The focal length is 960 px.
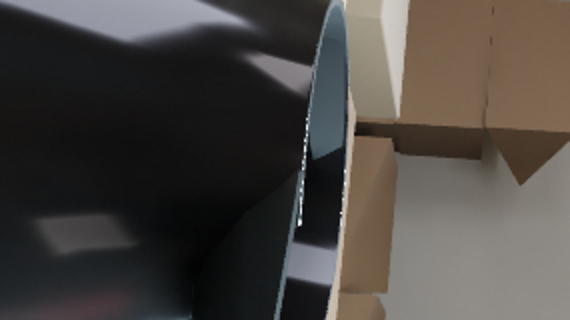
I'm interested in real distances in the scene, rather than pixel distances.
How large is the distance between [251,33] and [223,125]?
0.060 feet

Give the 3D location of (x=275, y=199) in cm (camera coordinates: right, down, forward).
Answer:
(-0.2, 0.7, 16.4)

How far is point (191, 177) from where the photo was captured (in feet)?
0.529

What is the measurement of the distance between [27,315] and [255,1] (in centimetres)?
6.6

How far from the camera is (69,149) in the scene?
158mm

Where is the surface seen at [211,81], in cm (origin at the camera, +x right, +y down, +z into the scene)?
(-1.2, -1.3, 16.4)

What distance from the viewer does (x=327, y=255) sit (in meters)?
0.232

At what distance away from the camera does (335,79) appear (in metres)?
0.225

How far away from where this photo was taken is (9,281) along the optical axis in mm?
161

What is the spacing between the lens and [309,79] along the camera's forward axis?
0.555ft

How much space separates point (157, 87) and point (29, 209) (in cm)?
2.8

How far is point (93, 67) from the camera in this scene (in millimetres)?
161

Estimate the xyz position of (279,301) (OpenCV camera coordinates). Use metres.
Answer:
(-0.001, 0.022, 0.152)

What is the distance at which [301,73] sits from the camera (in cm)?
16.9

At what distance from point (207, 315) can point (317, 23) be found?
0.056 metres

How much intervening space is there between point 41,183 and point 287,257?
1.58 inches

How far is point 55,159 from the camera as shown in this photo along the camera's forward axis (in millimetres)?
158

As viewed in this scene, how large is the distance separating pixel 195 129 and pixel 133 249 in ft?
0.073
